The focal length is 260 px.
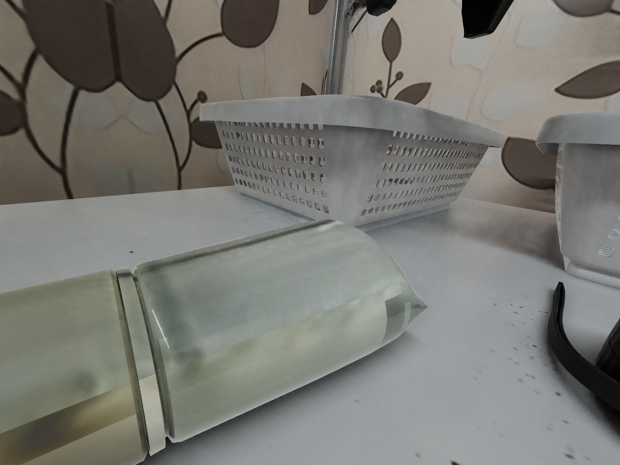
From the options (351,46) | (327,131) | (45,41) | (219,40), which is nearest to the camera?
(327,131)

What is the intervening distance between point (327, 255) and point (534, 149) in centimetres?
57.7

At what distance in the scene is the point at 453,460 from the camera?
0.230 feet

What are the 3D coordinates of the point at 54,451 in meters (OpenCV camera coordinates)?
(-0.038, 0.033, 0.040)

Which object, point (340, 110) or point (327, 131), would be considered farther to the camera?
point (327, 131)

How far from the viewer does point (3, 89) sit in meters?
0.26

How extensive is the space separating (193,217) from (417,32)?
59.5cm

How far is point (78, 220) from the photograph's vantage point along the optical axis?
213mm

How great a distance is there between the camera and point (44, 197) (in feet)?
1.01

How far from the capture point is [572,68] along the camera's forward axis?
42.3 cm

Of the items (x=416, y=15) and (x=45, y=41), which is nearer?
(x=45, y=41)

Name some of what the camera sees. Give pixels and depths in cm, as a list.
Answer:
- translucent bottle [319, 279]: 7.1 cm
- white plastic basket [362, 204]: 21.6 cm

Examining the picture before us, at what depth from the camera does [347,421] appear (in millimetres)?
78

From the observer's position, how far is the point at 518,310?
145 millimetres

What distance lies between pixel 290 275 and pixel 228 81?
0.49 m

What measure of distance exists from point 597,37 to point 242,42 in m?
0.56

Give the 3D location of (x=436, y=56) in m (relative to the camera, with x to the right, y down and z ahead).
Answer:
(0.255, -0.353, 0.529)

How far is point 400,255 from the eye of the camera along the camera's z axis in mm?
204
